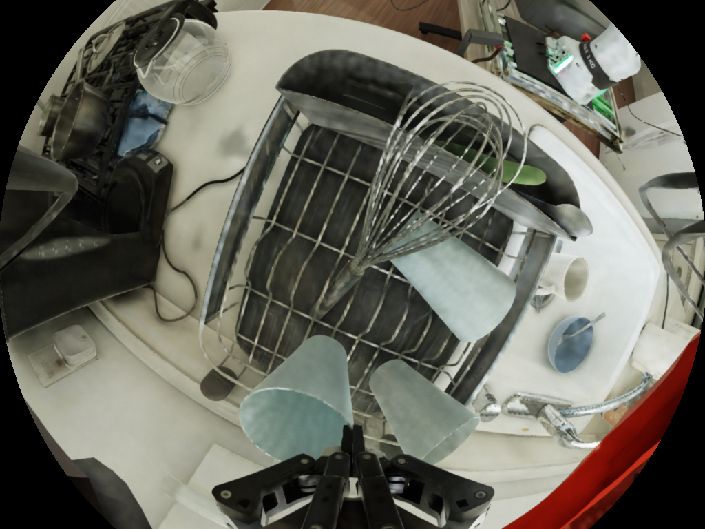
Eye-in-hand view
Measure the cup located at (x=436, y=412) to the metal whisk located at (x=335, y=288), straight line. Answer in centimeters. Return JSON. Answer: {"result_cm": 16}
Which would the camera see as farther away: the grey cutlery caddy located at (x=301, y=80) or the spot at (x=454, y=180)? Return JSON. Answer: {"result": "spot at (x=454, y=180)"}
In terms of distance from the camera, does the cup located at (x=436, y=412) exceed the spot at (x=245, y=229)? Return JSON. Answer: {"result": false}
Figure out whether the metal whisk located at (x=335, y=288) or the spot at (x=586, y=392) is nearer the camera. Return JSON. Answer: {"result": "metal whisk located at (x=335, y=288)"}
Camera-to-spot at (x=171, y=310) range? Answer in centimeters. Return JSON. Answer: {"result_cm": 36}
